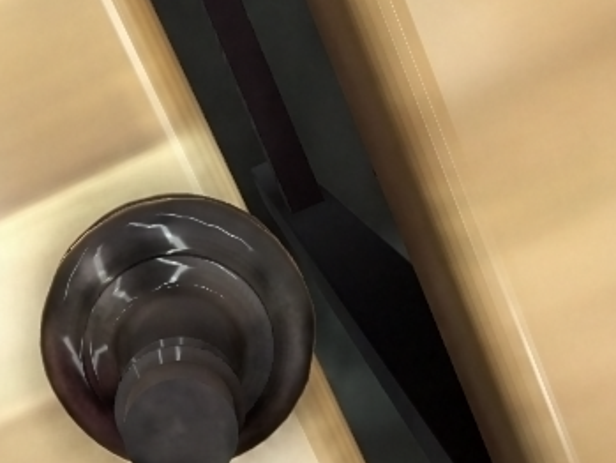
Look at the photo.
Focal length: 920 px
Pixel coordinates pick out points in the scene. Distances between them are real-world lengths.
pixel (465, 250) → pixel (196, 458) length - 5.6 cm
estimated depth of pixel (75, 32) - 11.9 cm
spatial distance pixel (609, 188) to pixel (75, 32) - 7.5 cm
which nearer pixel (265, 91) vs pixel (41, 106) - pixel (41, 106)
